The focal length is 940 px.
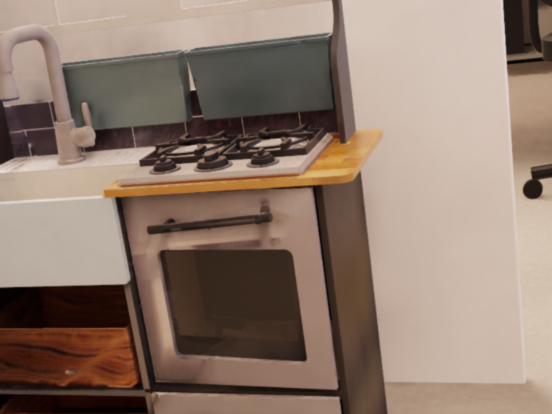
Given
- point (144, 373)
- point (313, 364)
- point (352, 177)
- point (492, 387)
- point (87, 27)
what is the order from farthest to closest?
point (492, 387)
point (87, 27)
point (144, 373)
point (313, 364)
point (352, 177)

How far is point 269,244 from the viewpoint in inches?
54.81

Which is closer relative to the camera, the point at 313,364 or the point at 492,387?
the point at 313,364

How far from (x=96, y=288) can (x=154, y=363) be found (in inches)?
10.90

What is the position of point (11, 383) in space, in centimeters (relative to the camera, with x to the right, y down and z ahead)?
(-45.9, 30.7, 161.2)

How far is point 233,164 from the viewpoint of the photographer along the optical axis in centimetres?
141.7

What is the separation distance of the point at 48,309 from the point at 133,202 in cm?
45.9

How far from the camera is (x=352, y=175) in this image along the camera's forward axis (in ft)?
4.353

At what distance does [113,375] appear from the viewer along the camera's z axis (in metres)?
1.545

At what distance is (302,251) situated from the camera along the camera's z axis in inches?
54.15

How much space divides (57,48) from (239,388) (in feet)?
2.146

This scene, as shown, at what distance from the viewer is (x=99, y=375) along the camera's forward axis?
5.096 feet

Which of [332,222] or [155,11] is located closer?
[332,222]

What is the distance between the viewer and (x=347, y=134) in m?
1.520

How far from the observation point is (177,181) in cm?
139.9

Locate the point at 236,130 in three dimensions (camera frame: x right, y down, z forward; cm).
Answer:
(-6.9, -13.3, 163.5)

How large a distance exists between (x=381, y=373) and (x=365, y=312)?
166 mm
